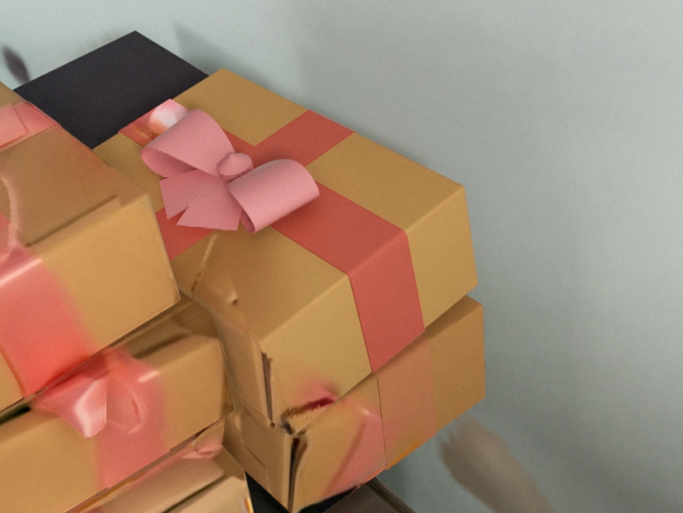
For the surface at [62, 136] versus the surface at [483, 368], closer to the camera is the surface at [62, 136].
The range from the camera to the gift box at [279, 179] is 354 mm.
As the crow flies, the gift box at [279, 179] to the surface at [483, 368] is 112 mm.
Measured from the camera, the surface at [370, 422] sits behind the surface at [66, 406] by 66 mm.
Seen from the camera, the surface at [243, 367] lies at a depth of 348 mm.
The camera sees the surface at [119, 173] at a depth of 319 mm.
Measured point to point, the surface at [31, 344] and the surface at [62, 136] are 68 mm apart.
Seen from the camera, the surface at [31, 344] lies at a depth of 305 mm.
